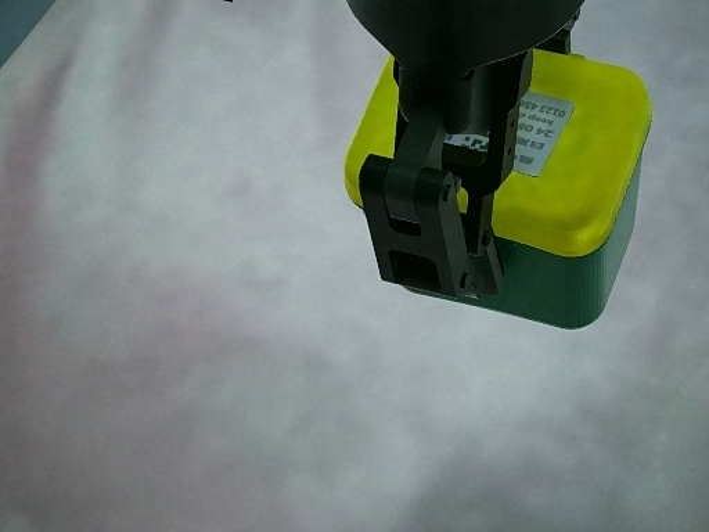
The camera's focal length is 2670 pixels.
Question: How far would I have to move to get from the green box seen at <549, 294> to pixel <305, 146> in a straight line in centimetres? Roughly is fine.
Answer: 23

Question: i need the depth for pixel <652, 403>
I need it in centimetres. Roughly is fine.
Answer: 98

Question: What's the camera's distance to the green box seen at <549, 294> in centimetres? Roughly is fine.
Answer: 85

